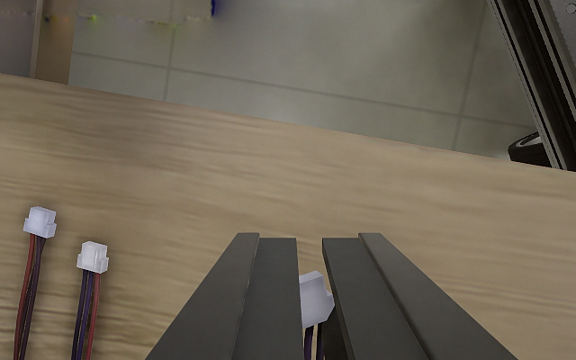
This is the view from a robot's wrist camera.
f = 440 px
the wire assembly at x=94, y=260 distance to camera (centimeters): 16
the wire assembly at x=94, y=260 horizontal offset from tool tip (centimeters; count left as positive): 7
